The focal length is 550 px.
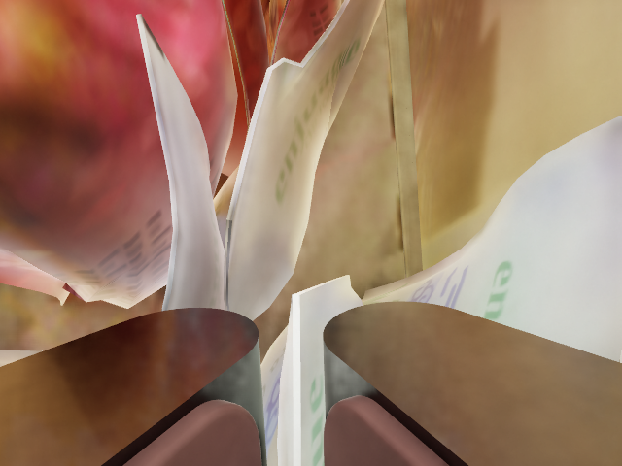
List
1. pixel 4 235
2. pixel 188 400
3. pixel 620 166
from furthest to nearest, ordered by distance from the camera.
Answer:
1. pixel 4 235
2. pixel 620 166
3. pixel 188 400

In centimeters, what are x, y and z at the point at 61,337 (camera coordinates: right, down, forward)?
(-11.4, 4.8, 25.2)

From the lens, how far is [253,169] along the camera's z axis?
10.3 cm

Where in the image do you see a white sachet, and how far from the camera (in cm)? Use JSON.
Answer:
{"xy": [185, 289], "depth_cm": 10.3}

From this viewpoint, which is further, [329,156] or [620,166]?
[329,156]

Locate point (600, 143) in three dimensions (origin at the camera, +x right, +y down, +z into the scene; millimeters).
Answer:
(54, -17, 103)

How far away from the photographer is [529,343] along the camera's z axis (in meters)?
0.064

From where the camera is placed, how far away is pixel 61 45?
0.325 ft

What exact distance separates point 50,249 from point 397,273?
187 millimetres

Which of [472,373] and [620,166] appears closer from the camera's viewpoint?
[472,373]

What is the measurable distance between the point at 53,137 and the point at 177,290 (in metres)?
0.041

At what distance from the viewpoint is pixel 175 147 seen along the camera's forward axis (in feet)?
0.325

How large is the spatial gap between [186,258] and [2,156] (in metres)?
0.038

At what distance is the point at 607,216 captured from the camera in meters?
0.099

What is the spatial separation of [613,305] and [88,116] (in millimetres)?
104

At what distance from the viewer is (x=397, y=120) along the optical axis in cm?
30.5

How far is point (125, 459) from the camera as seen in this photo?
48mm

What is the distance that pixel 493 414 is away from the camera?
2.00 inches
